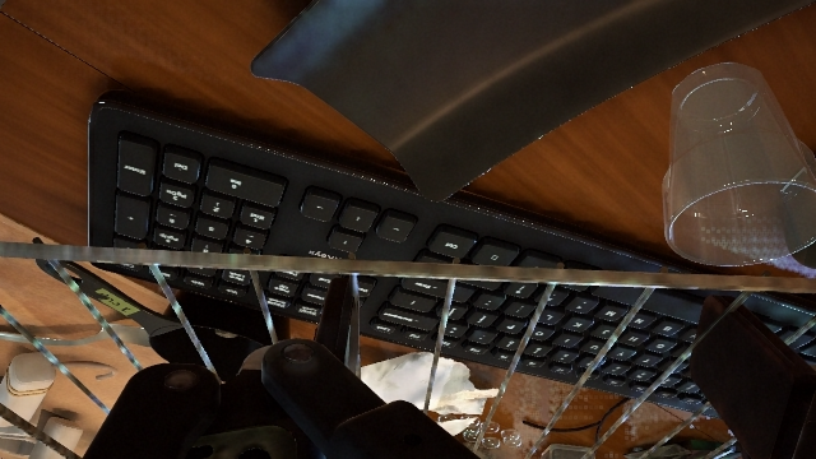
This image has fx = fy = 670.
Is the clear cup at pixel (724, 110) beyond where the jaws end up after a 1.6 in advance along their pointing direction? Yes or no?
yes

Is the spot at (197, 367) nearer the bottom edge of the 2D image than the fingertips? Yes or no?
yes

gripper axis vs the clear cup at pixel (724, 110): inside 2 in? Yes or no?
no

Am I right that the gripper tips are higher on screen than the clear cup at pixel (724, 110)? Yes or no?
no

